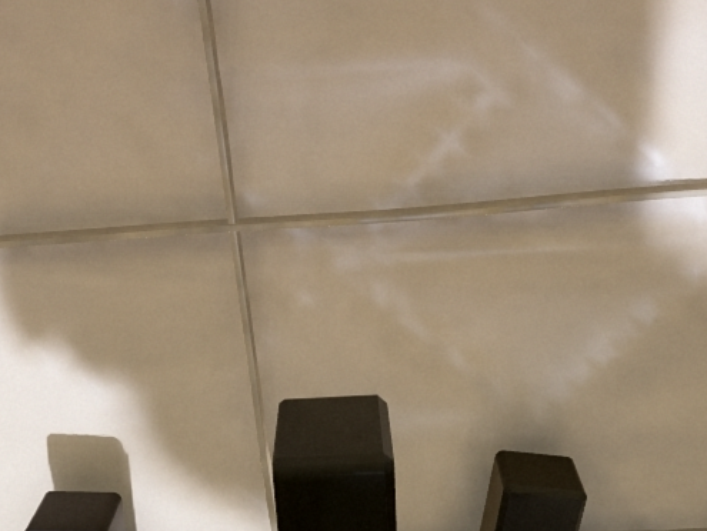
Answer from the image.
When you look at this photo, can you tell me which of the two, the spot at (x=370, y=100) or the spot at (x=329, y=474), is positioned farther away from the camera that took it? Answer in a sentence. I think the spot at (x=370, y=100).
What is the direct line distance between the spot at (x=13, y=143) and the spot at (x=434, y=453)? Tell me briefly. roughly 9cm
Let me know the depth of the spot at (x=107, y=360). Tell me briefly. Estimated at 16cm.
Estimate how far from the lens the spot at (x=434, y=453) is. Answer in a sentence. It's about 16cm away.
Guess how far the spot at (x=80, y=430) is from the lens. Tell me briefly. Looks like 16cm.
